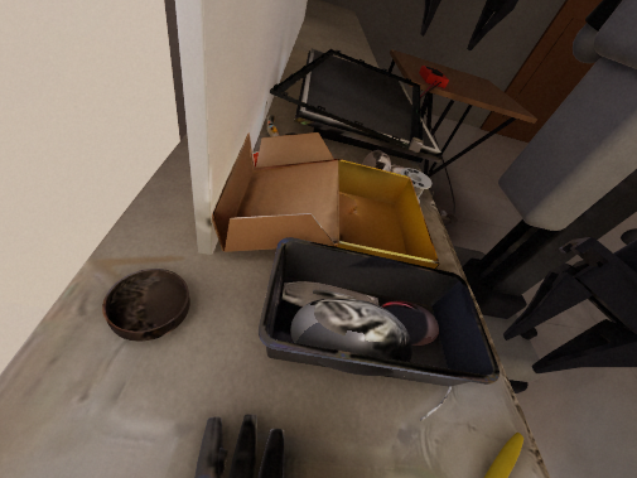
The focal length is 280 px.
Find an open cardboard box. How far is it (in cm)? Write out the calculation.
Location: (261, 193)
Endpoints: (223, 188), (418, 203)
Size in the image = √((418 − 223)² + (203 − 188)²) = 196 px
Real size ≈ 26.5 cm
Distance from the camera = focal length × real size ÷ size in the image = 280 × 26.5 ÷ 196 = 37.9 cm
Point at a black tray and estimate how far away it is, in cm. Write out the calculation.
Location: (474, 356)
Endpoints: (266, 295), (485, 331)
Size in the image = √((485 − 266)² + (331 − 295)²) = 222 px
Real size ≈ 20.7 cm
Distance from the camera = focal length × real size ÷ size in the image = 280 × 20.7 ÷ 222 = 26.1 cm
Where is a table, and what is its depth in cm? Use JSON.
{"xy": [481, 95], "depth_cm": 118.0}
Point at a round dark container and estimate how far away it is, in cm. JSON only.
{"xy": [140, 305], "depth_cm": 25.1}
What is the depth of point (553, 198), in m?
0.539
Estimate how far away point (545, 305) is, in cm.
23.0
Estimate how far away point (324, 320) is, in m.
0.219
